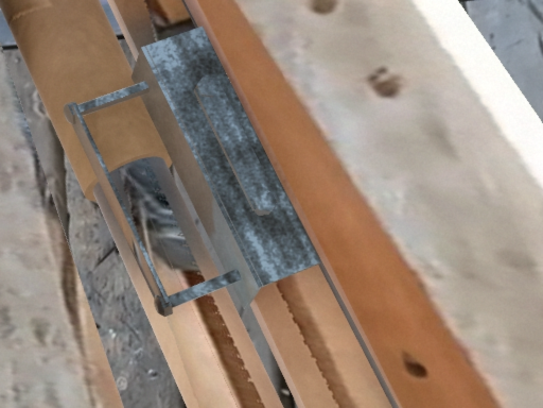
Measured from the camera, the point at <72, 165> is 119 cm away.
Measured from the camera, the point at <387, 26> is 112 cm away.
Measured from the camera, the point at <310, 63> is 112 cm away.
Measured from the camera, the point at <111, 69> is 119 cm away.
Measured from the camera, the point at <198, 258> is 115 cm away.
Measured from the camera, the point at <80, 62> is 118 cm away.
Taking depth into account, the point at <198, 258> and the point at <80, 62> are 15 cm apart.
